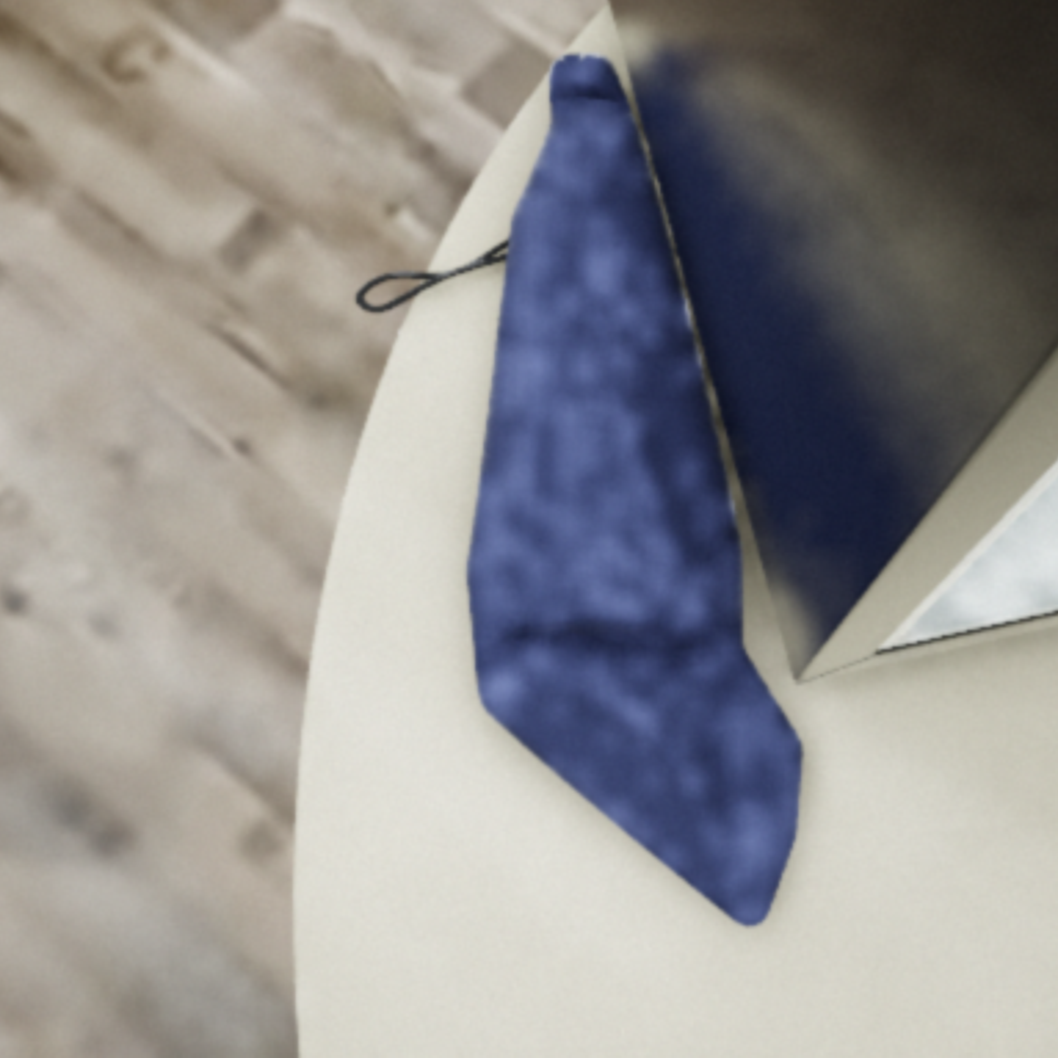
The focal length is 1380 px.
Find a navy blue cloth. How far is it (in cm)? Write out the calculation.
Location: (570, 421)
Edges: (470, 541), (726, 472)
Size in the image = √((726 − 470)² + (541 − 472)²) = 265 px
Real size ≈ 8.5 cm
Distance from the camera = focal length × real size / size in the image = 1380 × 8.5 / 265 = 44.3 cm
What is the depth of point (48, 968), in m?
1.060
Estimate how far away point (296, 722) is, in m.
1.141
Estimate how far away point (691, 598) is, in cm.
42.5
